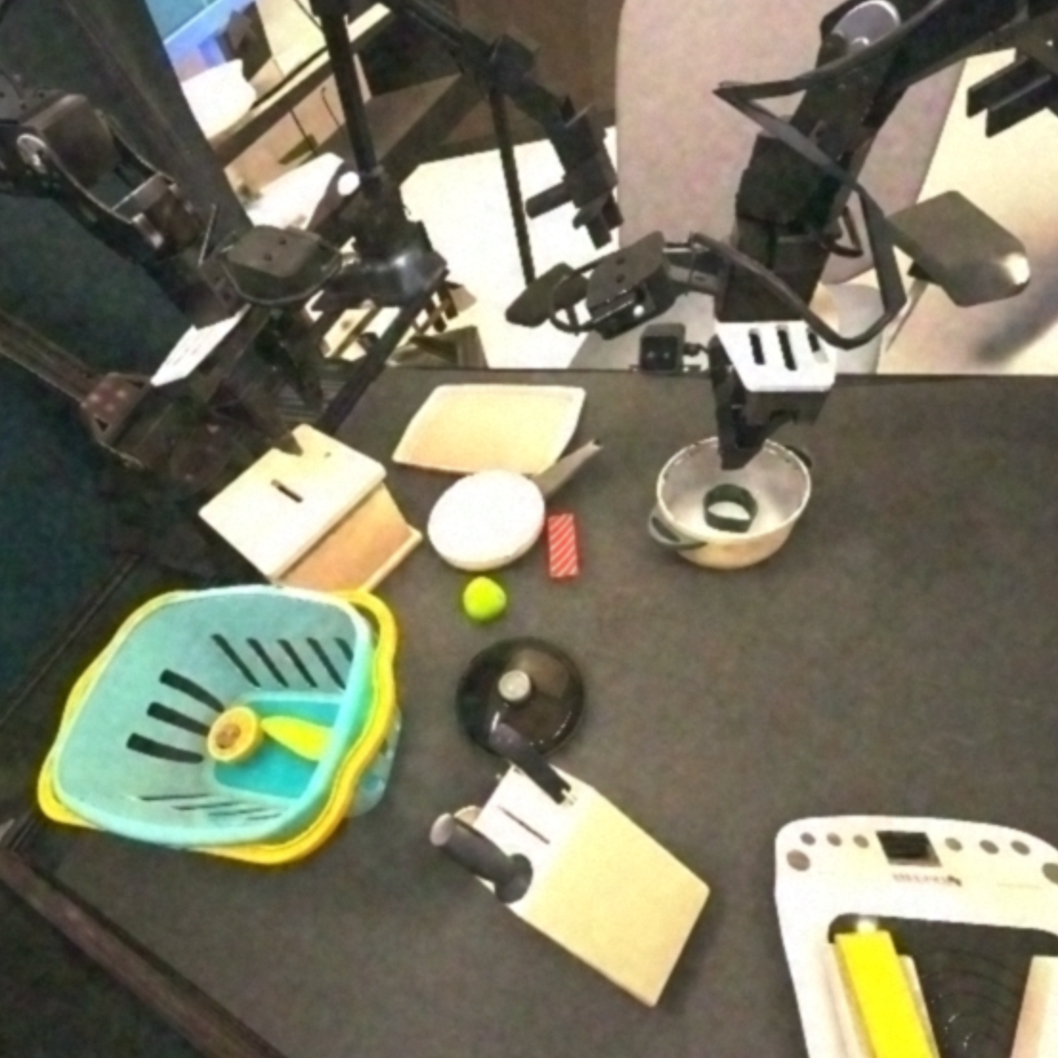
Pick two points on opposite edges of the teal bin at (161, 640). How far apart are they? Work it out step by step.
True size ≈ 27.0 cm
Opposite edges: (74, 686), (397, 742)
Size in pixels = √((397 − 74)² + (742 − 686)²) = 328 px
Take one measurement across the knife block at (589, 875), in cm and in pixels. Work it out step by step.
True size ≈ 14.5 cm
Opposite edges: (487, 805), (685, 942)
Size in pixels = √((685 − 487)² + (942 − 805)²) = 241 px
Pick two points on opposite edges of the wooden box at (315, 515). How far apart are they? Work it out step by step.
True size ≈ 18.2 cm
Opposite edges: (259, 459), (381, 581)
Size in pixels = √((381 − 259)² + (581 − 459)²) = 173 px
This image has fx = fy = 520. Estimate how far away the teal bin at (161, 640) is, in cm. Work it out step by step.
Distance from the camera = focal length × true size / size in pixels = 520 × 27.0 / 328 = 42.8 cm
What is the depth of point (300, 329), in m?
0.444
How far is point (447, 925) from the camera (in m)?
0.371
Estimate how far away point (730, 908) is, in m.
0.331
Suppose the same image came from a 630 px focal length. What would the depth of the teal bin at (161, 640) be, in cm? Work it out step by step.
Distance from the camera = focal length × true size / size in pixels = 630 × 27.0 / 328 = 51.9 cm
